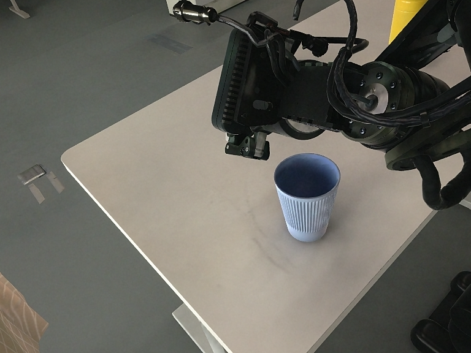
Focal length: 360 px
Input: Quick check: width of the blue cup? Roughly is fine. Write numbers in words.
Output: seven centimetres
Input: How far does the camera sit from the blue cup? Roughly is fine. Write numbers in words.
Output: fifty centimetres
